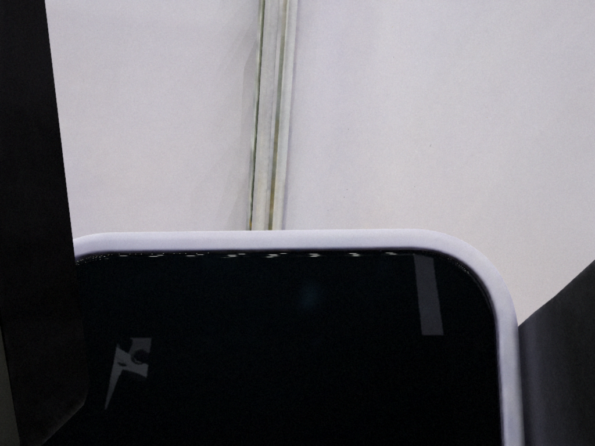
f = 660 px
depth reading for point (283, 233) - 9.8 cm
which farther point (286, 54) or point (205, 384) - Point (286, 54)
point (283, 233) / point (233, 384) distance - 2.3 cm
